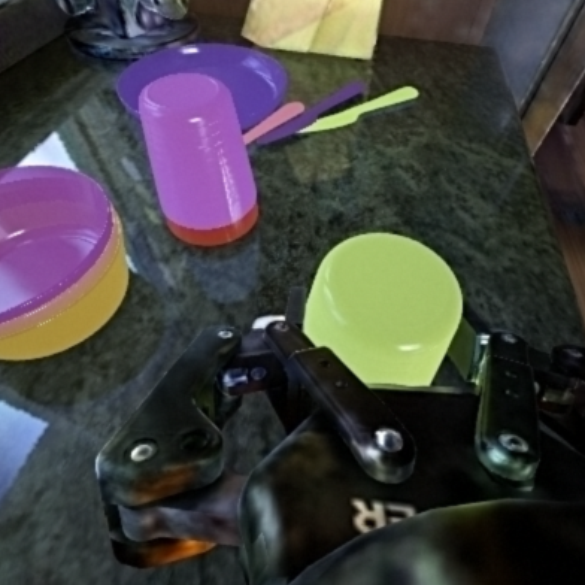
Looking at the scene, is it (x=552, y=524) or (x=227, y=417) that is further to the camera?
(x=227, y=417)

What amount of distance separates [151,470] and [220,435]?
0.014m

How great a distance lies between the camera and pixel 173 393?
0.295 ft

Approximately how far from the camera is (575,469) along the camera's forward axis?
0.074 meters

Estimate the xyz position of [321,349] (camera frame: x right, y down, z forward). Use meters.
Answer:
(0.008, 0.016, 0.101)

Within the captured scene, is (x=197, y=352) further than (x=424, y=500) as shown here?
Yes

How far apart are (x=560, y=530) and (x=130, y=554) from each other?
3.12 inches

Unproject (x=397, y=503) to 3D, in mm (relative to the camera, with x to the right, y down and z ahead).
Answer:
(20, 39, 66)

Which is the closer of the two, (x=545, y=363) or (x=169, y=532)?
(x=169, y=532)

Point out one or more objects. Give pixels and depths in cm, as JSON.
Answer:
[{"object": "magenta bowl", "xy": [5, 251], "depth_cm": 25.2}, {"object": "purple plastic knife", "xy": [281, 133], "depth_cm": 35.9}, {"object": "yellow bowl", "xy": [24, 318], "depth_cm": 17.9}]

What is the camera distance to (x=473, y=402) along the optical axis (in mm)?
92

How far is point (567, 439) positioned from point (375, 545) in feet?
0.351

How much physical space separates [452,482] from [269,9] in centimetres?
55.1

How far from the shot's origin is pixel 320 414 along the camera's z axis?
88 mm

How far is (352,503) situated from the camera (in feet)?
0.218

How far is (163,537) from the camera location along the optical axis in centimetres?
7.7

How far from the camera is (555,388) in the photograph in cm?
11.4

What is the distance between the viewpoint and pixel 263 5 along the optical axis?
17.33 inches
